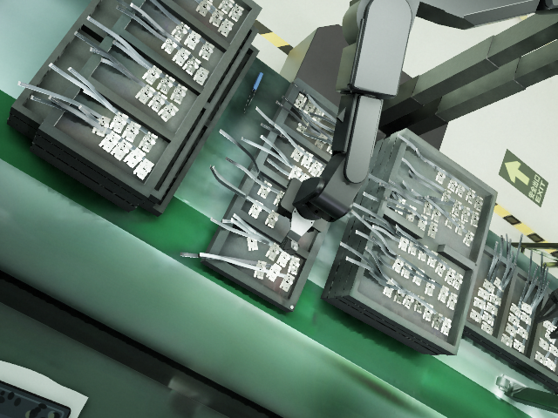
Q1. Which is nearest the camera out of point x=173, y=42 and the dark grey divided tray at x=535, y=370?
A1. point x=173, y=42

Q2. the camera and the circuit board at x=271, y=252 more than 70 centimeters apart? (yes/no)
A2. yes

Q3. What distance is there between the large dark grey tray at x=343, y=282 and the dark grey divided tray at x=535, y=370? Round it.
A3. 61 centimeters

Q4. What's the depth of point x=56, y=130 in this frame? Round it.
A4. 103 centimeters

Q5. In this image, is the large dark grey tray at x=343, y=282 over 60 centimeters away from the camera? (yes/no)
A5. yes

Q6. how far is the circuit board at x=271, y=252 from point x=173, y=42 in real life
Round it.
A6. 47 centimeters

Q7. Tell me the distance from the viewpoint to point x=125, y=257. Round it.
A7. 118 centimeters

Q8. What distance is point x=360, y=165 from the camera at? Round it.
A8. 105 centimeters

